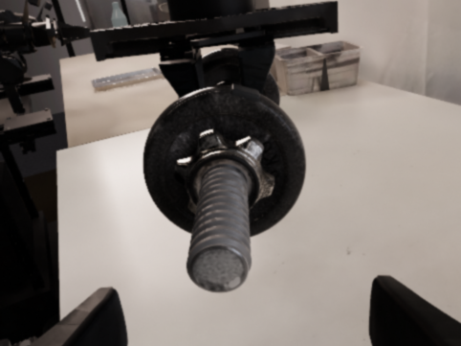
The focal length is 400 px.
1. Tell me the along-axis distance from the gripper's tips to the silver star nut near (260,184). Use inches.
4.0 in.
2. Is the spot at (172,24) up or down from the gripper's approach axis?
Up.
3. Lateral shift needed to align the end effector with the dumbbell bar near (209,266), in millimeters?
Left: 13 mm.
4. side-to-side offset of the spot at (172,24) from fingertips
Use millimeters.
Left: 41 mm.
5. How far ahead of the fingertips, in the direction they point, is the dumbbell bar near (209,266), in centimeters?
2.9 cm.
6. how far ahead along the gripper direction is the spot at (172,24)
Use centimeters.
17.3 cm.
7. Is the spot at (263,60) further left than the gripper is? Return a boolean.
False
